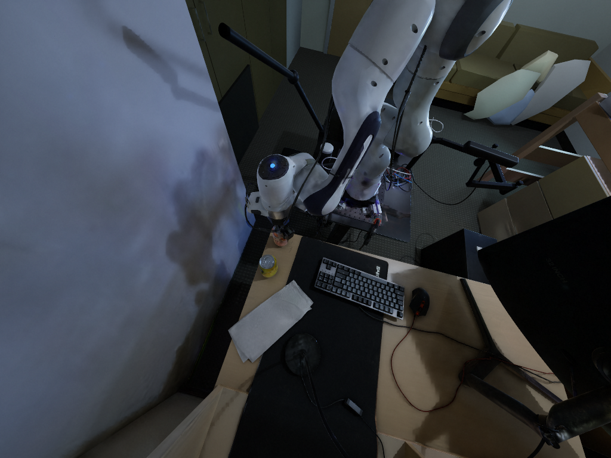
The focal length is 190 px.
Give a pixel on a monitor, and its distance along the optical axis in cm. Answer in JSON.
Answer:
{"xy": [576, 344], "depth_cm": 49.6}

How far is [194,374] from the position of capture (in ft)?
3.971

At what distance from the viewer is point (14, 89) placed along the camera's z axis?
0.990 ft

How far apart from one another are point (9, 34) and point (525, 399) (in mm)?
1569

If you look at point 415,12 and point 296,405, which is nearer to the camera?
point 415,12

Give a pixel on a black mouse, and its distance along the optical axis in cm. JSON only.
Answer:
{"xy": [421, 303], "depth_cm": 73.4}

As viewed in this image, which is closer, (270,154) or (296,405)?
(296,405)

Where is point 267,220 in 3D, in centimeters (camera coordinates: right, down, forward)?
(-35.7, -8.0, 172.8)

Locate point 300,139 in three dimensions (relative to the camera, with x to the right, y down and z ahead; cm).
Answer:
(-6.0, -106.2, 221.7)

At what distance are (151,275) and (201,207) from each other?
0.337m

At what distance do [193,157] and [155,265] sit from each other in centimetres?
43.1

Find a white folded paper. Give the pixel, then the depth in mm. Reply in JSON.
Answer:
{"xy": [278, 308], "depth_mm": 701}

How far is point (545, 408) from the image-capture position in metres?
0.651

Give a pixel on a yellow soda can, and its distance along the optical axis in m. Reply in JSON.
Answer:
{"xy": [268, 263], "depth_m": 0.663}

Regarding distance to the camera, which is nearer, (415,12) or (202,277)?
(415,12)

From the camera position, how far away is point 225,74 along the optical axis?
1430 millimetres

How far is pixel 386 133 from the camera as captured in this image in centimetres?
61.8

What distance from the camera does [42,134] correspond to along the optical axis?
34.3 cm

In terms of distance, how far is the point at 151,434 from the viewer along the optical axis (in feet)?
2.376

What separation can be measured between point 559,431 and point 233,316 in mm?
1468

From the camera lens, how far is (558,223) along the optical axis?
1.668 feet
